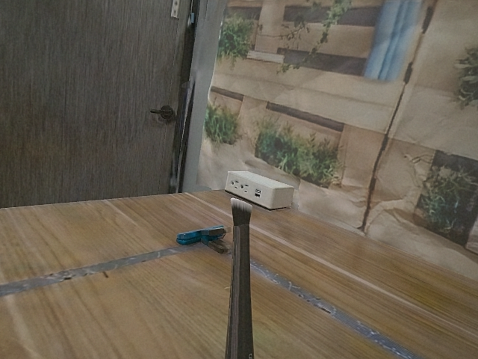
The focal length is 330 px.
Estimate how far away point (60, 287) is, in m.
0.307
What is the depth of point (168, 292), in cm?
32.6
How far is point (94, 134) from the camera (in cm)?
177.8
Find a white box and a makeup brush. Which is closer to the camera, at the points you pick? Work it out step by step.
White box: pixel (256, 191), depth ≈ 67.1 cm
Makeup brush: pixel (239, 280), depth ≈ 13.3 cm
Comparison: 13.3 < 67.1
Answer: makeup brush
